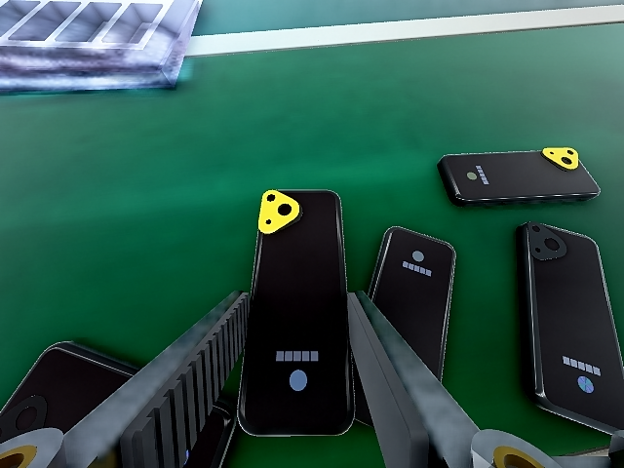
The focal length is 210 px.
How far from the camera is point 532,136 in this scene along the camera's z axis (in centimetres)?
19.1

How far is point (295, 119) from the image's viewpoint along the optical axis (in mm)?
198

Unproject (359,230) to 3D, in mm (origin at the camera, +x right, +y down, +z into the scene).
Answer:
(35, -3, 152)

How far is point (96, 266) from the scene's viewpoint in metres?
0.141

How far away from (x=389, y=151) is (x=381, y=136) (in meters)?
0.018

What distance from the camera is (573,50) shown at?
0.811 ft

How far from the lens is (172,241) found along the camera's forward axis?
14.8cm

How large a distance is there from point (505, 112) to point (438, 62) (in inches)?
3.72

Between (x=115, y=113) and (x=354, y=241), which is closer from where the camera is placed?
(x=354, y=241)

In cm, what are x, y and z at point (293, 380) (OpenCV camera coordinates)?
(-0.7, 6.0, 8.5)

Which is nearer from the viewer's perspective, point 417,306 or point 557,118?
point 417,306

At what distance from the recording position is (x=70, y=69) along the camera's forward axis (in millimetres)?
195

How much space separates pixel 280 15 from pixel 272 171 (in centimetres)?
25.7

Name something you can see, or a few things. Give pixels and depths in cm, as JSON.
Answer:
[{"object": "black phone cover", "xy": [555, 381], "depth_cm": 10.8}, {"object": "yellow triangular plate", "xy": [267, 212], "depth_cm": 11.5}]

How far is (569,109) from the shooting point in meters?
0.206

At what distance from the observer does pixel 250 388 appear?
8.4cm

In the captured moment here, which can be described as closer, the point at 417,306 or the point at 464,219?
the point at 417,306

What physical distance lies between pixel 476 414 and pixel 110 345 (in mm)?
209
